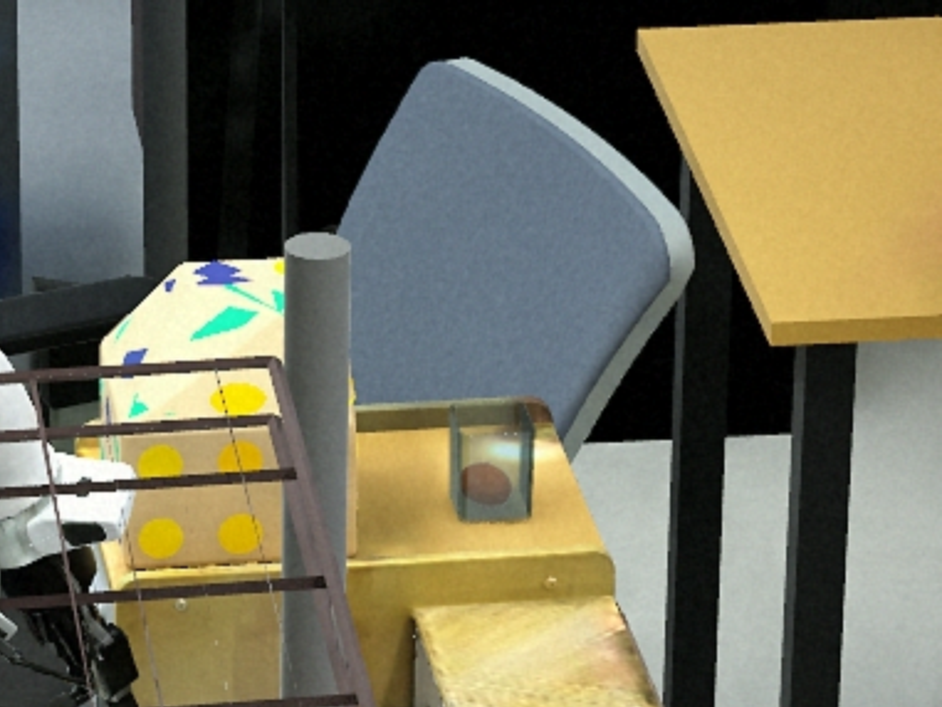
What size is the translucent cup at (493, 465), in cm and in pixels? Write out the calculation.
Physical size ≈ 9.7 cm
Edges: (493, 400), (493, 521)
Size in pixels = 521 - 400 = 121 px
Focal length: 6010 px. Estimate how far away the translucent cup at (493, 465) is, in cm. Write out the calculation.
Distance = focal length · physical size / size in pixels = 6010 · 9.7 / 121 = 481.8 cm
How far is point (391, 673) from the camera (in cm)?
460.3
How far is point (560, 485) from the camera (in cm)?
472.3
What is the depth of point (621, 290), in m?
5.405
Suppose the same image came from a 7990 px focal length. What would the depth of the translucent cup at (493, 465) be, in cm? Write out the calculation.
Distance = focal length · physical size / size in pixels = 7990 · 9.7 / 121 = 640.5 cm
